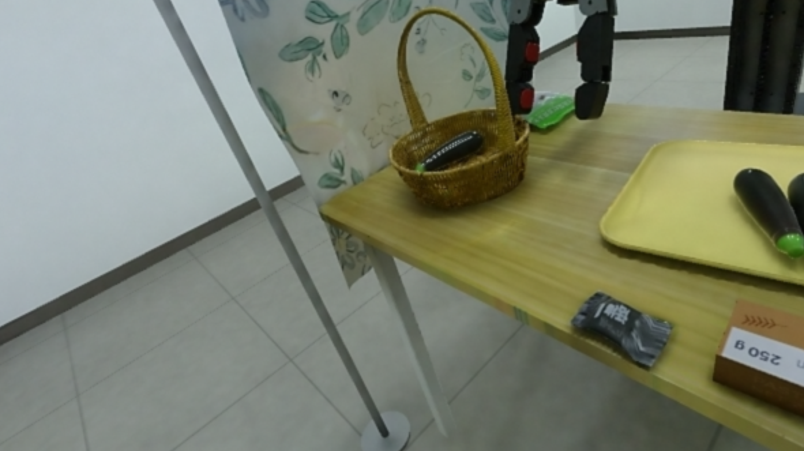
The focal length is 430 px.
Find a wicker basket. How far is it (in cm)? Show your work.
Location: (470, 168)
Endpoints: (453, 208), (469, 26)
Size in the image = √((469 − 453)² + (208 − 26)²) = 183 px
Actual size ≈ 28.1 cm
Depth = focal length × actual size ÷ size in the image = 430 × 28.1 ÷ 183 = 66.0 cm
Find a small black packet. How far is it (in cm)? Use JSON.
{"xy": [592, 315], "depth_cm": 44.2}
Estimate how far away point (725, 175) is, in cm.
62.8
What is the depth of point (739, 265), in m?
0.474
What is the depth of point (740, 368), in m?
0.345
